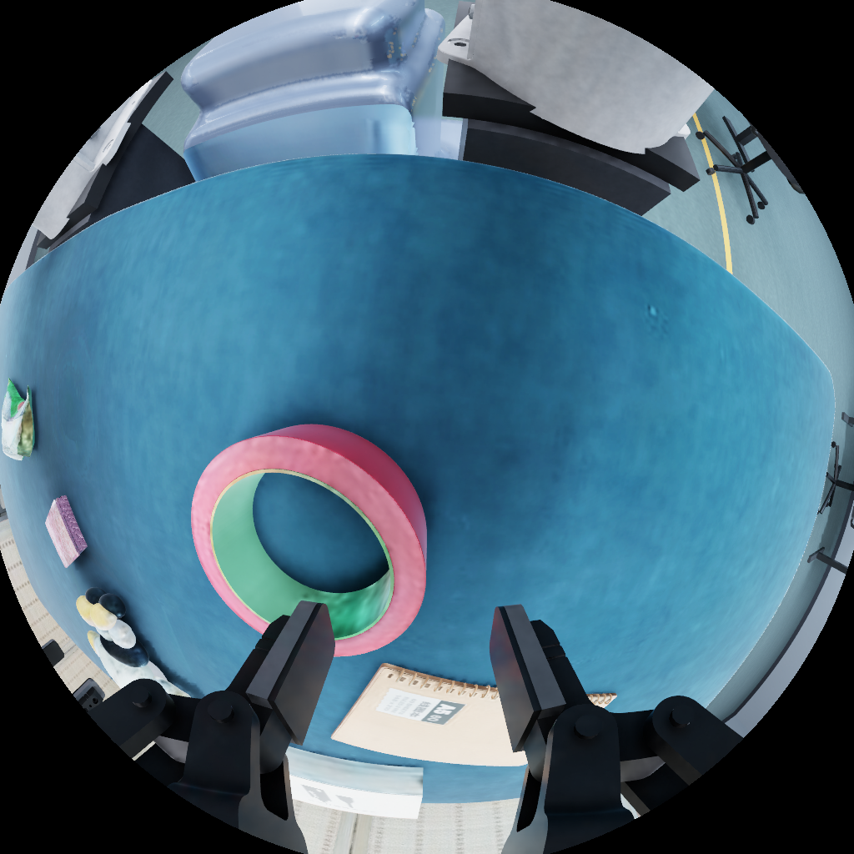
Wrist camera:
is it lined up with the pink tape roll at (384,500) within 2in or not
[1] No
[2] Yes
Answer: [2]
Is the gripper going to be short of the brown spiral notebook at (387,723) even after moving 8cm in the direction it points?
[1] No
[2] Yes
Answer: [1]
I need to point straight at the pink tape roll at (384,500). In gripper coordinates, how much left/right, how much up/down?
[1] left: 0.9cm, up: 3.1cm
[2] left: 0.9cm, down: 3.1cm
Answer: [1]
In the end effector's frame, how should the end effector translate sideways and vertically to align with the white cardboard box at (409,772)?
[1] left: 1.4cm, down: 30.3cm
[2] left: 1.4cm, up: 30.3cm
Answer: [1]
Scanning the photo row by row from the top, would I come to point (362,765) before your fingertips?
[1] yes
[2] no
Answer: [2]
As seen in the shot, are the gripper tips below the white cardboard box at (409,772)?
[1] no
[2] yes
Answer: [1]
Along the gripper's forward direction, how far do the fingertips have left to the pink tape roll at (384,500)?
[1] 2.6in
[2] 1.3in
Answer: [2]
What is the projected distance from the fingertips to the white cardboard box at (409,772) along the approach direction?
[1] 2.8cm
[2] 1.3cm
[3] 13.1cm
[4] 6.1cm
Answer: [4]
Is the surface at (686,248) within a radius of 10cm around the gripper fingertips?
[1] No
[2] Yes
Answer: [1]
